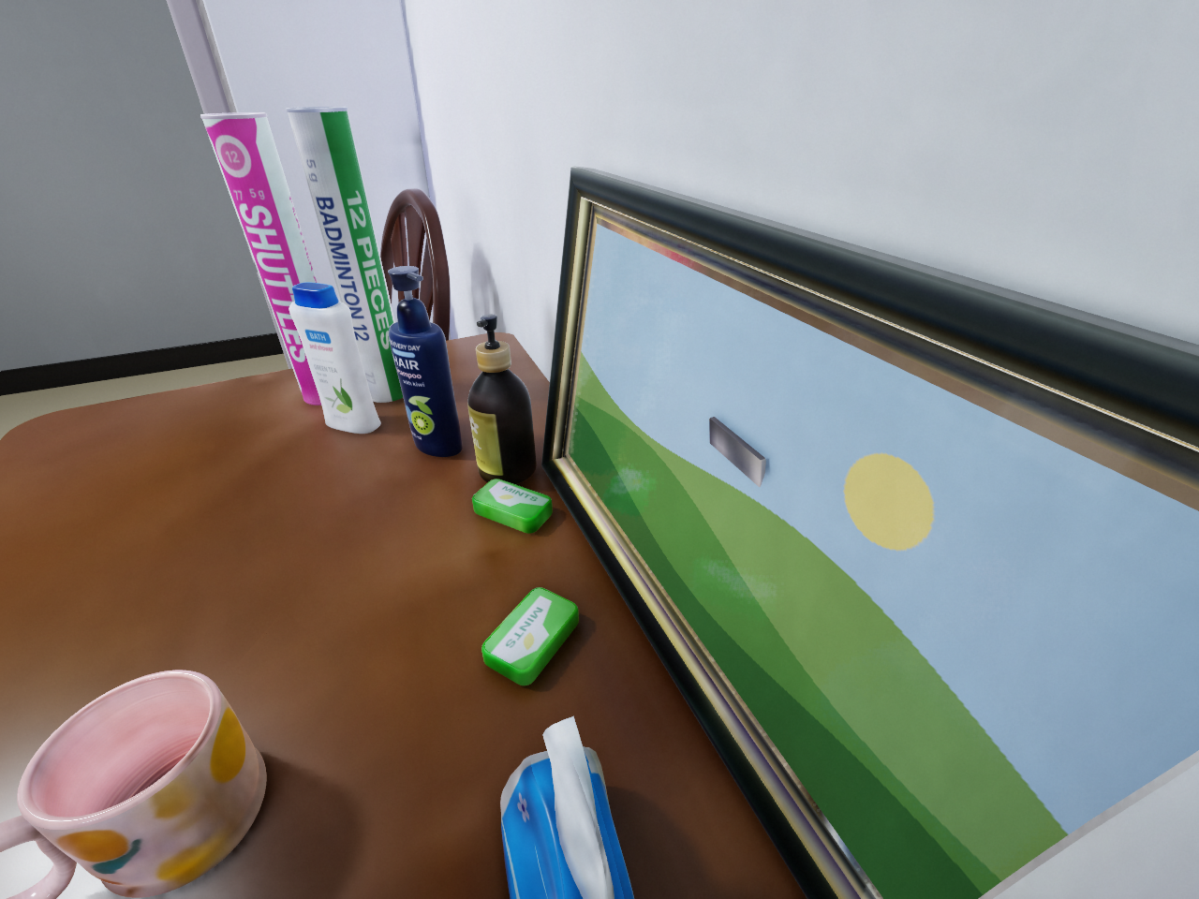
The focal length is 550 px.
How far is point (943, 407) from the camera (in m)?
0.24
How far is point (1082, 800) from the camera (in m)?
0.21
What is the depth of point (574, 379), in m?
0.62
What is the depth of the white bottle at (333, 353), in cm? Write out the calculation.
Real span ≈ 21.1 cm
Edges: (310, 281), (359, 433)
Span in pixels = √((359 − 310)² + (433 − 281)²) = 160 px
Distance from the camera = focal length × real span ÷ span in pixels = 550 × 21.1 ÷ 160 = 72.5 cm
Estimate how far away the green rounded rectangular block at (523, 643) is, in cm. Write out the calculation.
Real span ≈ 8.6 cm
Edges: (500, 673), (560, 596)
Span in pixels = √((560 − 500)² + (673 − 596)²) = 98 px
Distance from the camera = focal length × real span ÷ span in pixels = 550 × 8.6 ÷ 98 = 48.3 cm
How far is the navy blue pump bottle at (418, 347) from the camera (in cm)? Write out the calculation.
Real span ≈ 24.5 cm
Edges: (399, 266), (445, 456)
Span in pixels = √((445 − 399)² + (456 − 266)²) = 195 px
Distance from the camera = focal length × real span ÷ span in pixels = 550 × 24.5 ÷ 195 = 69.1 cm
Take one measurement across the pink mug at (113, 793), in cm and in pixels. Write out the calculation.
Real span ≈ 12.4 cm
Edges: (67, 719), (173, 890)
Span in pixels = √((173 − 67)² + (890 − 719)²) = 201 px
